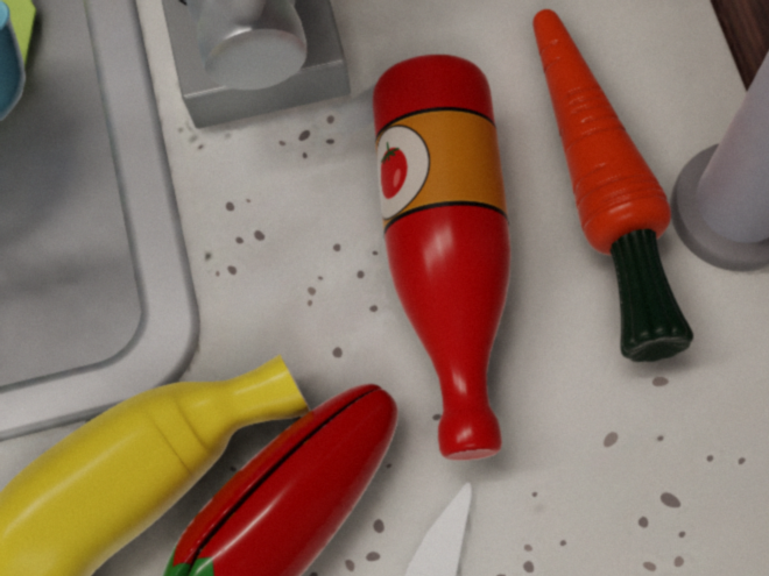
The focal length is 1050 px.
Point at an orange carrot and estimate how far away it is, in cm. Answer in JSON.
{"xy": [629, 228], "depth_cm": 28.8}
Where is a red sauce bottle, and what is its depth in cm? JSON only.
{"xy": [454, 262], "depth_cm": 27.1}
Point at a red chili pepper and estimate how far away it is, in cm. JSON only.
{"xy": [227, 549], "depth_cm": 25.1}
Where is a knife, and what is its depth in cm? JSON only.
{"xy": [435, 553], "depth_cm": 27.9}
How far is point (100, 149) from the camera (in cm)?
39.1
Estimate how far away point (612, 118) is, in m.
0.303
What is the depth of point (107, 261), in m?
0.378
